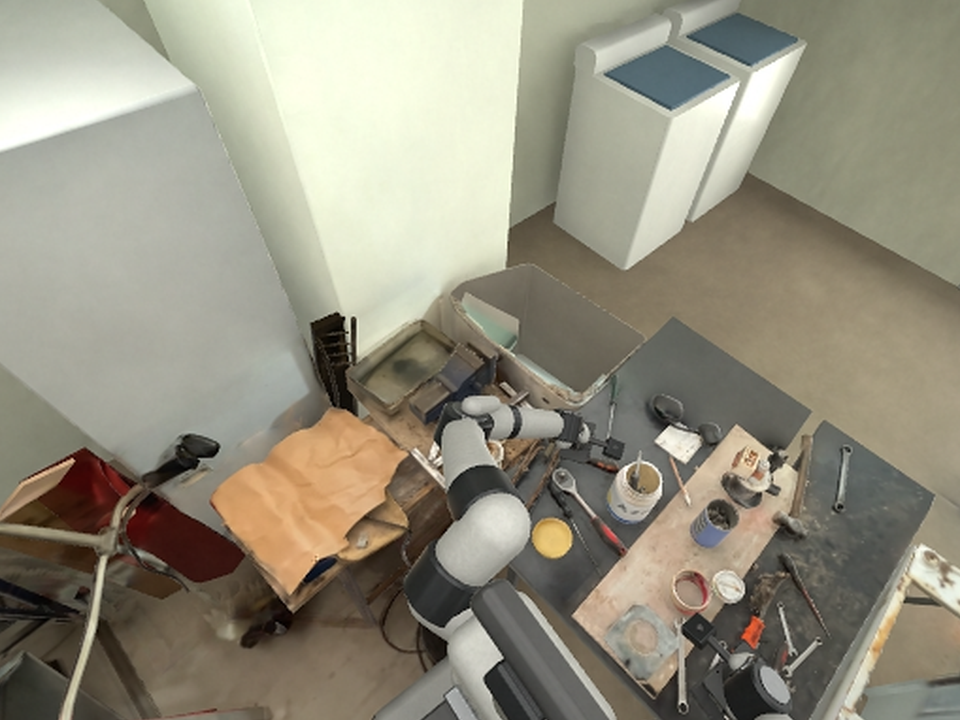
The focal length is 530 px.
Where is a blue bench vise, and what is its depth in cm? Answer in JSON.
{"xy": [476, 374], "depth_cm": 139.2}
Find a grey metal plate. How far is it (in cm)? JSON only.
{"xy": [649, 662], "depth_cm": 107.0}
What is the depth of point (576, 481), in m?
1.298
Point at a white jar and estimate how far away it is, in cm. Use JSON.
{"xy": [634, 507], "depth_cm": 115.9}
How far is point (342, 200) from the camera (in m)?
1.172
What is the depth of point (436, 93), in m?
1.169
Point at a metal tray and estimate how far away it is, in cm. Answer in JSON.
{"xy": [389, 364], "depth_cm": 153.0}
